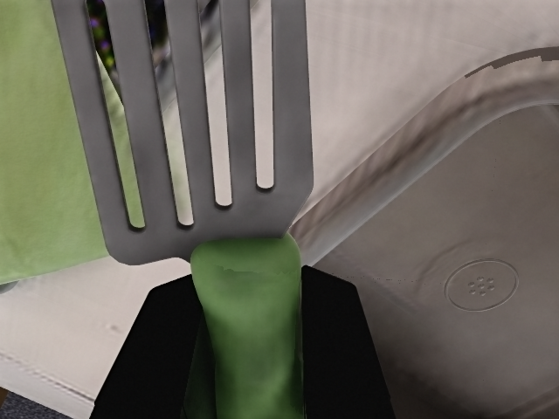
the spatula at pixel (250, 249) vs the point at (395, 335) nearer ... the spatula at pixel (250, 249)
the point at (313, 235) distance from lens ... 154 millimetres
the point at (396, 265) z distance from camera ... 246 millimetres
